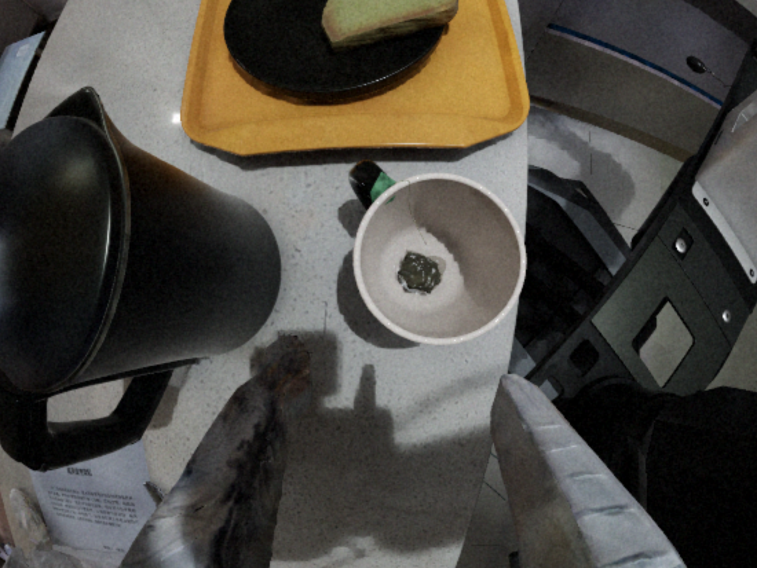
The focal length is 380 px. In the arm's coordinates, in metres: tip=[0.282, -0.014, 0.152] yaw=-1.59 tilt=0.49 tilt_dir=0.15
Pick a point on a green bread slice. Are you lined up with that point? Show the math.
Green bread slice: pixel (423, 2)
Where the gripper would land: (377, 327)
Gap right in the image ≈ 0.045 m
Gap up in the image ≈ 0.265 m
Image right, in the arm's axes = (cos(yaw), sin(yaw)) = (cos(-1.59), sin(-1.59)) = (-0.019, -1.000)
Image up, in the arm's axes = (-sin(yaw), cos(yaw)) = (1.000, -0.019)
Move = gap right · image right + gap up · image up = 0.045 · (-0.019, -1.000) + 0.265 · (1.000, -0.019) = (0.264, -0.050) m
Goal = tip + move = (0.282, -0.014) + (0.264, -0.050) = (0.546, -0.064) m
Length of the move = √(0.264² + (-0.050)²) = 0.269 m
Lined up (within 0.02 m)? 0.269 ≥ 0.02, so no
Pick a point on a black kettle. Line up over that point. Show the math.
Black kettle: pixel (158, 248)
Where the gripper would land: (377, 327)
Gap right in the image ≈ -0.083 m
Gap up in the image ≈ 0.041 m
Image right, in the arm's axes = (cos(yaw), sin(yaw)) = (cos(-1.59), sin(-1.59)) = (-0.019, -1.000)
Image up, in the arm's axes = (-sin(yaw), cos(yaw)) = (1.000, -0.019)
Move = gap right · image right + gap up · image up = -0.083 · (-0.019, -1.000) + 0.041 · (1.000, -0.019) = (0.043, 0.082) m
Goal = tip + move = (0.282, -0.014) + (0.043, 0.082) = (0.325, 0.068) m
Length of the move = √(0.043² + 0.082²) = 0.093 m
Lined up before the move (within 0.02 m)? 0.093 ≥ 0.02, so no
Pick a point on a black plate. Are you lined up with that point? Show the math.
Black plate: pixel (286, 28)
Where the gripper would land: (377, 327)
Gap right in the image ≈ -0.074 m
Gap up in the image ≈ 0.268 m
Image right, in the arm's axes = (cos(yaw), sin(yaw)) = (cos(-1.59), sin(-1.59)) = (-0.019, -1.000)
Image up, in the arm's axes = (-sin(yaw), cos(yaw)) = (1.000, -0.019)
Move = gap right · image right + gap up · image up = -0.074 · (-0.019, -1.000) + 0.268 · (1.000, -0.019) = (0.269, 0.069) m
Goal = tip + move = (0.282, -0.014) + (0.269, 0.069) = (0.551, 0.055) m
Length of the move = √(0.269² + 0.069²) = 0.278 m
Lined up (within 0.02 m)? 0.278 ≥ 0.02, so no
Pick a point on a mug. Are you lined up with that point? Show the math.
Mug: pixel (452, 266)
Where the gripper would land: (377, 327)
Gap right in the image ≈ 0.056 m
Gap up in the image ≈ 0.045 m
Image right, in the arm's axes = (cos(yaw), sin(yaw)) = (cos(-1.59), sin(-1.59)) = (-0.019, -1.000)
Image up, in the arm's axes = (-sin(yaw), cos(yaw)) = (1.000, -0.019)
Move = gap right · image right + gap up · image up = 0.056 · (-0.019, -1.000) + 0.045 · (1.000, -0.019) = (0.044, -0.057) m
Goal = tip + move = (0.282, -0.014) + (0.044, -0.057) = (0.326, -0.071) m
Length of the move = √(0.044² + (-0.057)²) = 0.072 m
Lined up (within 0.02 m)? 0.072 ≥ 0.02, so no
